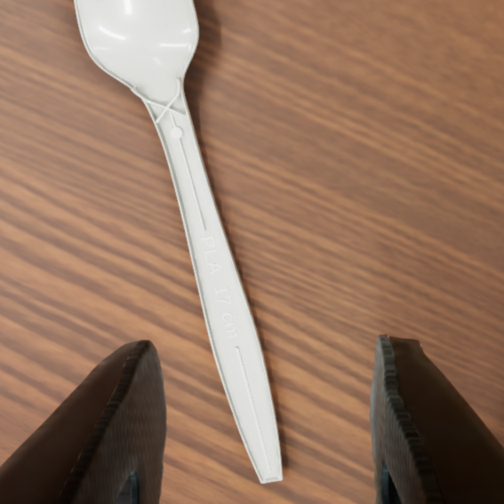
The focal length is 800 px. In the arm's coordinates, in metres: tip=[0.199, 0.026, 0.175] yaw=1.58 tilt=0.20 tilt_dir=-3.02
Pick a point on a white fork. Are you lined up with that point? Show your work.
White fork: pixel (150, 60)
Where the gripper would land: (286, 135)
Offset right in the picture ≈ -0.031 m
Offset up in the picture ≈ 0.022 m
Picture right, in the arm's axes = (cos(yaw), sin(yaw)) = (cos(1.58), sin(1.58)) = (-0.009, 1.000)
Picture up, in the arm's axes = (-sin(yaw), cos(yaw)) = (-1.000, -0.009)
Move = offset right × picture right + offset up × picture up = -0.031 × (-0.009, 1.000) + 0.022 × (-1.000, -0.009) = (-0.022, -0.031) m
New position = tip + move = (0.199, 0.026) + (-0.022, -0.031) = (0.177, -0.005) m
Distance to move = √((-0.022)² + (-0.031)²) = 0.038 m
Lined up (within 0.02 m)? 0.038 ≥ 0.02, so no
